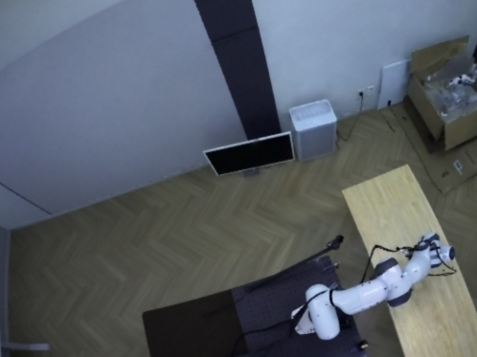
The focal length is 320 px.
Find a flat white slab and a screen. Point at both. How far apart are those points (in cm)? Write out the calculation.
Flat white slab: pixel (389, 83), depth: about 262.6 cm
Screen: pixel (238, 153), depth: about 259.3 cm
Difference across the image: about 156.1 cm
Depth difference = 262.6 - 259.3 = 3.3 cm
Total distance = sqrt(difference across the image^2 + depth difference^2) = sqrt(156.1^2 + 3.3^2) = 156.1 cm
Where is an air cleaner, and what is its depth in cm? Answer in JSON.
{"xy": [311, 134], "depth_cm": 252.1}
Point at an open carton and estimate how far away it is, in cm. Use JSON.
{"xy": [439, 73], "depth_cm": 227.9}
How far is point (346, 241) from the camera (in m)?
2.399
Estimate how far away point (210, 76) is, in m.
2.197
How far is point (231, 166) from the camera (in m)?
2.750
